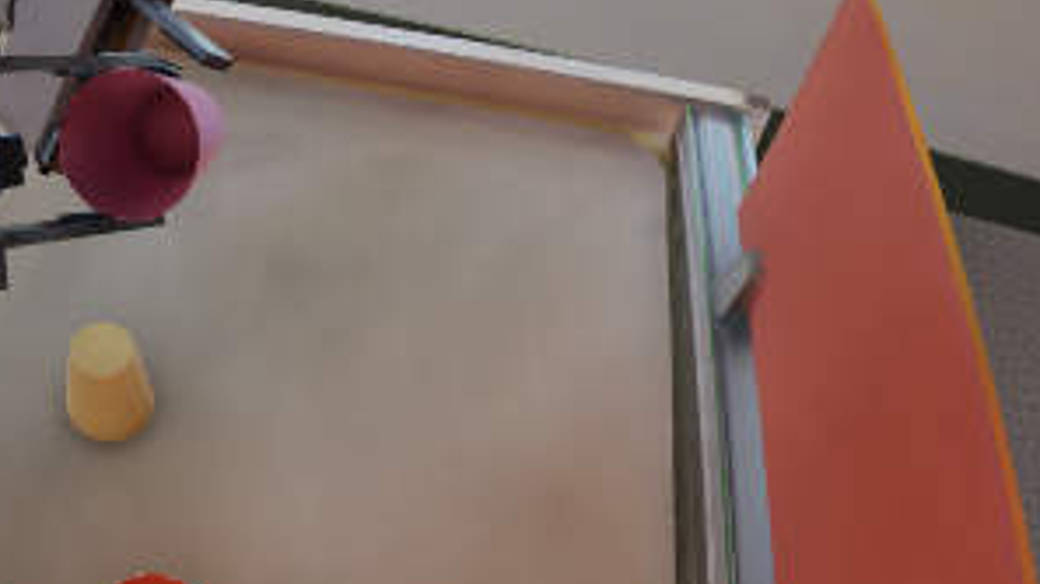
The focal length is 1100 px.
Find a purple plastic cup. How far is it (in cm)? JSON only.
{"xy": [110, 152], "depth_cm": 57.9}
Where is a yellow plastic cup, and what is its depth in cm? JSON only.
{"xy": [103, 400], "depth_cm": 84.4}
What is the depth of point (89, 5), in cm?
65.8
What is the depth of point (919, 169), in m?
0.678
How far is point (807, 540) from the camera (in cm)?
74.1
